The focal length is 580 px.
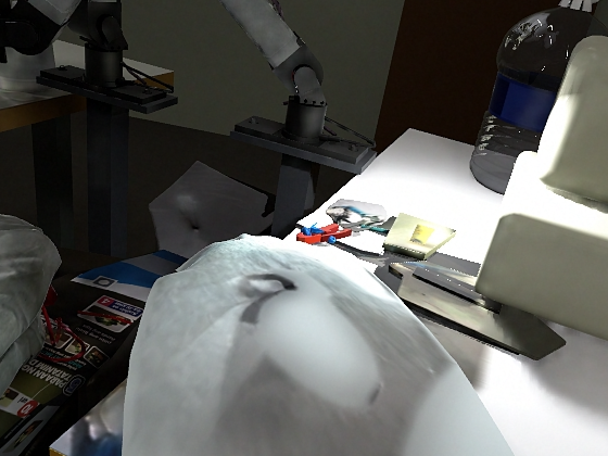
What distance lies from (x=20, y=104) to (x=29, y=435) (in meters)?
0.575

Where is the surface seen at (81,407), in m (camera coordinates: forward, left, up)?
(0.839, 0.317, -0.257)

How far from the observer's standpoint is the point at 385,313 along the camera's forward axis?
0.527 m

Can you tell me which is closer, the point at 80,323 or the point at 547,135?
the point at 547,135

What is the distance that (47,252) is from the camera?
78.0cm

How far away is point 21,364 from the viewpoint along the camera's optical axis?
0.765 meters

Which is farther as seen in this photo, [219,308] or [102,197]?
[102,197]

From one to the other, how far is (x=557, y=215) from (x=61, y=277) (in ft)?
2.562

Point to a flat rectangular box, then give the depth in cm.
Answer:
(397,245), 69.0 cm

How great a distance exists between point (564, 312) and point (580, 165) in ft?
0.521

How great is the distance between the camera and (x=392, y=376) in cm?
44.8

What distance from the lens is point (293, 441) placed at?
37.5cm

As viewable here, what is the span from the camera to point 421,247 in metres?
0.697

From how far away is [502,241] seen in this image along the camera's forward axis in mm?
592

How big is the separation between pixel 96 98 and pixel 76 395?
0.501 metres

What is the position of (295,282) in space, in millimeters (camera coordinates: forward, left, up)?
(525, 7, -49)

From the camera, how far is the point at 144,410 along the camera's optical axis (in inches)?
15.71

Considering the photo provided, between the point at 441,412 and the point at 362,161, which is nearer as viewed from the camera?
the point at 441,412
